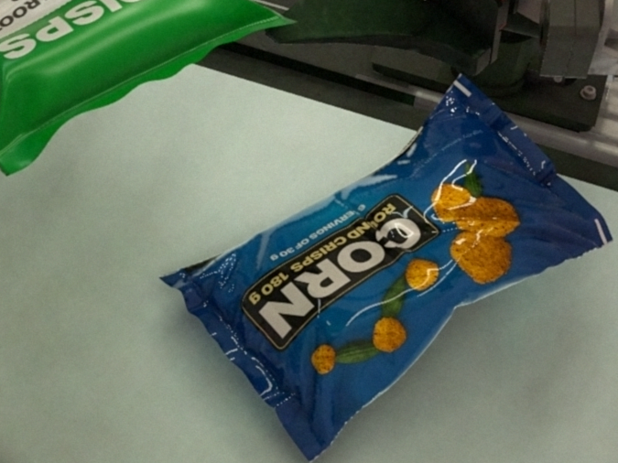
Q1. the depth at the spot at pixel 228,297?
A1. The distance from the camera to the spot at pixel 228,297 comes out to 0.702 m.

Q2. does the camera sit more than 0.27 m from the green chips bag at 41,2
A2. Yes.

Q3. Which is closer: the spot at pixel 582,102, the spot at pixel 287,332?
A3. Measured from the camera, the closer of the spot at pixel 582,102 and the spot at pixel 287,332 is the spot at pixel 287,332.

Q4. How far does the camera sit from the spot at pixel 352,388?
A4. The distance from the camera to the spot at pixel 352,388 comes out to 0.653 m.

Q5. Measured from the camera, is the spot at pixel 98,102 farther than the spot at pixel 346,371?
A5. No.

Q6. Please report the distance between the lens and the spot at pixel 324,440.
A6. The distance from the camera to the spot at pixel 324,440 comes out to 0.649 m.

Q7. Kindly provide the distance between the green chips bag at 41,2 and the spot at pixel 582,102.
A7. The green chips bag at 41,2 and the spot at pixel 582,102 sit about 0.502 m from each other.

